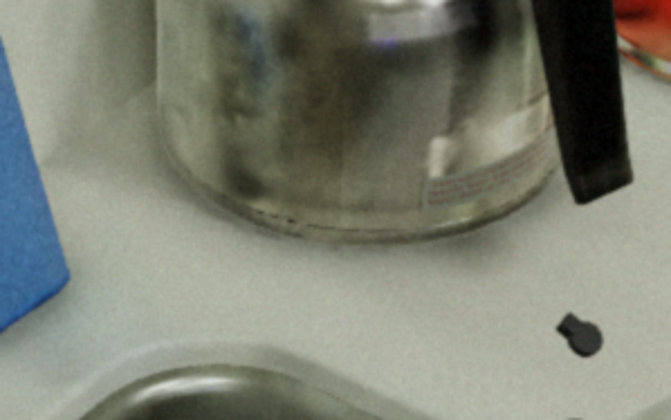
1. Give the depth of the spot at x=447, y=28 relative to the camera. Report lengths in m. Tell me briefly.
Roughly 1.30 m from the viewpoint.
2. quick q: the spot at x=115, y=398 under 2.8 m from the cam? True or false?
True
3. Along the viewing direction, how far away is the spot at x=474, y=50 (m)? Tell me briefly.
Roughly 1.30 m.
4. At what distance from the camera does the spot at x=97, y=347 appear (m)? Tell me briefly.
Around 1.30 m.
